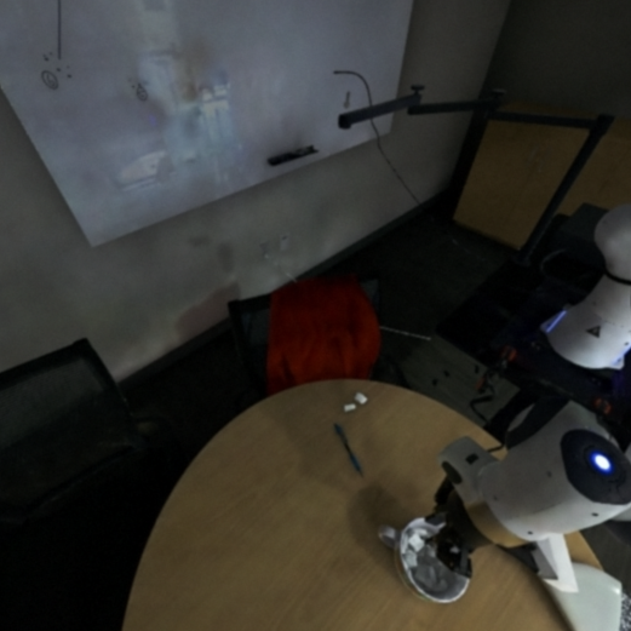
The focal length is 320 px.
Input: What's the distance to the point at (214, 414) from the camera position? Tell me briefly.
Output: Roughly 161.8 cm.
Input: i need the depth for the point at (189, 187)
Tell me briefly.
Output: 126.0 cm.
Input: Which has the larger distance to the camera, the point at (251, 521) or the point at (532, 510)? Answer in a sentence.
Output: It would be the point at (251, 521).
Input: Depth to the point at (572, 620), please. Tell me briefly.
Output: Roughly 61.4 cm.
